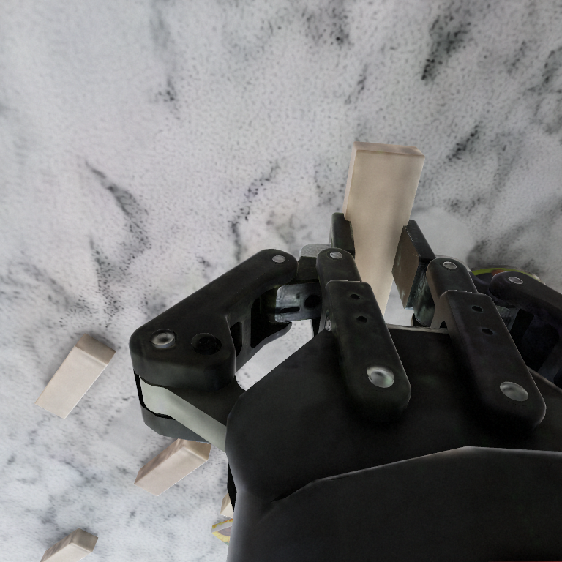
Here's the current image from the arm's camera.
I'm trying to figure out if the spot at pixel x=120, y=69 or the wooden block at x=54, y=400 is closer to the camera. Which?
The spot at pixel x=120, y=69, I think.

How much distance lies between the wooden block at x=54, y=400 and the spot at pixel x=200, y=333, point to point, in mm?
roughly 263 mm

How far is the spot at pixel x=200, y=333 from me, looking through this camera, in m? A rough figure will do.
Looks like 0.09 m.

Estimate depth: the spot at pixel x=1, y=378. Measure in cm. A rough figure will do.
About 31 cm.

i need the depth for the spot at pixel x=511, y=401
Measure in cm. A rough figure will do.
Close to 7 cm.

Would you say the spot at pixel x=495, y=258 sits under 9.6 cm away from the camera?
No.

